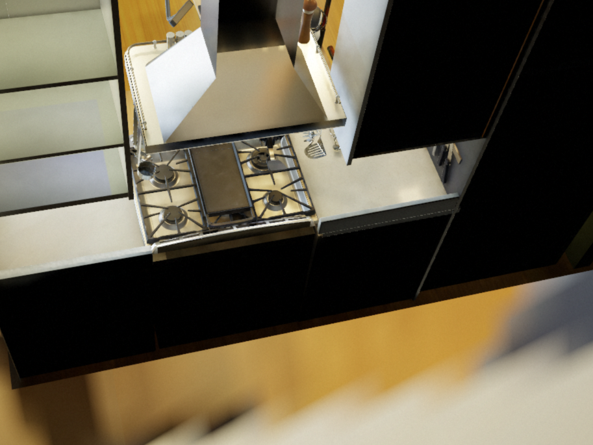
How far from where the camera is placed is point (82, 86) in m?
3.123

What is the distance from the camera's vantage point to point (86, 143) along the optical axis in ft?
9.775

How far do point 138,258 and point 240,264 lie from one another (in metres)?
0.546

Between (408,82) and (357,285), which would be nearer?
(408,82)

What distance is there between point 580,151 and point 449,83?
1.096m

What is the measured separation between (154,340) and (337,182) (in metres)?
1.241

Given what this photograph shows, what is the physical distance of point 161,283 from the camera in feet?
12.936

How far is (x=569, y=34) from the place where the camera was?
3196 millimetres

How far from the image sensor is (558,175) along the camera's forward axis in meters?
4.156

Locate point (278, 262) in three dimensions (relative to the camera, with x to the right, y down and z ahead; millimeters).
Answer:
(-87, 192, 4072)

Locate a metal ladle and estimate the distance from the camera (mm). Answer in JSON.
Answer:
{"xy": [143, 167], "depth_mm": 3516}

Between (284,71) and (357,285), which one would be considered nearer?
(284,71)

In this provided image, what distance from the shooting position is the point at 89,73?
2.711 m

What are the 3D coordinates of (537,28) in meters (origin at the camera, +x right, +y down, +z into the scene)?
(0.874, -0.702, 3.097)

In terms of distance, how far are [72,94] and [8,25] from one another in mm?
378

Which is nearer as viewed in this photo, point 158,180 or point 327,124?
point 327,124

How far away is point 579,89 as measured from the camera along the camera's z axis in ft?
11.763

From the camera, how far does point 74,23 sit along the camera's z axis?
2825mm

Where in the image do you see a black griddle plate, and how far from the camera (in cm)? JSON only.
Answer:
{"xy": [219, 168], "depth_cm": 395.7}
